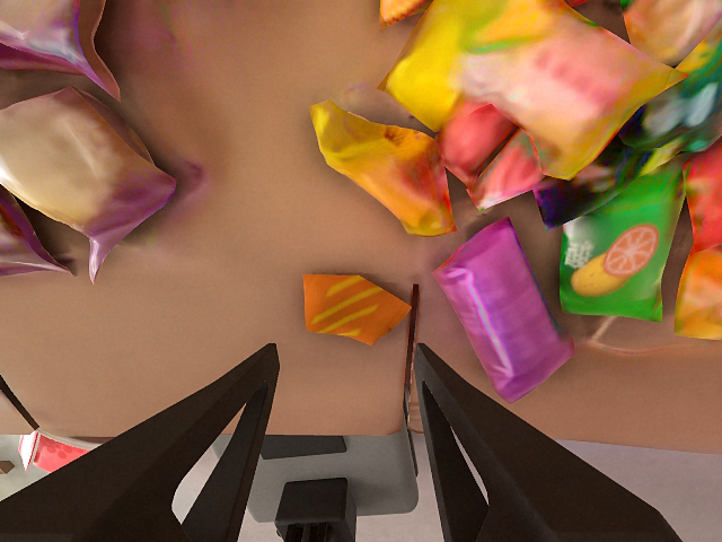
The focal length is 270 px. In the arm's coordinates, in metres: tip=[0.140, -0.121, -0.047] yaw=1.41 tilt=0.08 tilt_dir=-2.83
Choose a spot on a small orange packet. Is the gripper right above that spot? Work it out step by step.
Small orange packet: pixel (361, 304)
Going straight down, the gripper lands at: (349, 331)
Error right in the image ≈ 0.006 m
Error up in the image ≈ 0.014 m
Image right, in the arm's axes = (cos(yaw), sin(yaw)) = (cos(1.41), sin(1.41)) = (0.160, 0.987)
Image up, in the arm's axes = (-sin(yaw), cos(yaw)) = (-0.987, 0.160)
Move = error right × image right + error up × image up = 0.006 × (0.160, 0.987) + 0.014 × (-0.987, 0.160) = (-0.013, 0.008) m
New position = tip + move = (0.140, -0.121) + (-0.013, 0.008) = (0.127, -0.113) m
Length of the move = √((-0.013)² + 0.008²) = 0.015 m
Lined up (within 0.02 m)? 0.015 < 0.02, so yes
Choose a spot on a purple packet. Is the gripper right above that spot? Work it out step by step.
Purple packet: pixel (504, 320)
Going straight down, the gripper lands at: (349, 331)
Error right in the image ≈ 0.069 m
Error up in the image ≈ 0.012 m
Image right, in the arm's axes = (cos(yaw), sin(yaw)) = (cos(1.41), sin(1.41)) = (0.160, 0.987)
Image up, in the arm's axes = (-sin(yaw), cos(yaw)) = (-0.987, 0.160)
Move = error right × image right + error up × image up = 0.069 × (0.160, 0.987) + 0.012 × (-0.987, 0.160) = (-0.001, 0.070) m
New position = tip + move = (0.140, -0.121) + (-0.001, 0.070) = (0.139, -0.051) m
Length of the move = √((-0.001)² + 0.070²) = 0.070 m
Lined up (within 0.02 m)? 0.070 ≥ 0.02, so no
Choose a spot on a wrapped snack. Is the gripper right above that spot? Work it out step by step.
Wrapped snack: pixel (109, 162)
Going straight down, the gripper lands at: (349, 331)
Error right in the image ≈ -0.079 m
Error up in the image ≈ 0.076 m
Image right, in the arm's axes = (cos(yaw), sin(yaw)) = (cos(1.41), sin(1.41)) = (0.160, 0.987)
Image up, in the arm's axes = (-sin(yaw), cos(yaw)) = (-0.987, 0.160)
Move = error right × image right + error up × image up = -0.079 × (0.160, 0.987) + 0.076 × (-0.987, 0.160) = (-0.088, -0.066) m
New position = tip + move = (0.140, -0.121) + (-0.088, -0.066) = (0.052, -0.187) m
Length of the move = √((-0.088)² + (-0.066)²) = 0.110 m
Lined up (within 0.02 m)? 0.110 ≥ 0.02, so no
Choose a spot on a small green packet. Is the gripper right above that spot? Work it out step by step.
Small green packet: pixel (626, 234)
Going straight down, the gripper lands at: (349, 331)
Error right in the image ≈ 0.106 m
Error up in the image ≈ 0.051 m
Image right, in the arm's axes = (cos(yaw), sin(yaw)) = (cos(1.41), sin(1.41)) = (0.160, 0.987)
Image up, in the arm's axes = (-sin(yaw), cos(yaw)) = (-0.987, 0.160)
Move = error right × image right + error up × image up = 0.106 × (0.160, 0.987) + 0.051 × (-0.987, 0.160) = (-0.033, 0.113) m
New position = tip + move = (0.140, -0.121) + (-0.033, 0.113) = (0.107, -0.008) m
Length of the move = √((-0.033)² + 0.113²) = 0.118 m
Lined up (within 0.02 m)? 0.118 ≥ 0.02, so no
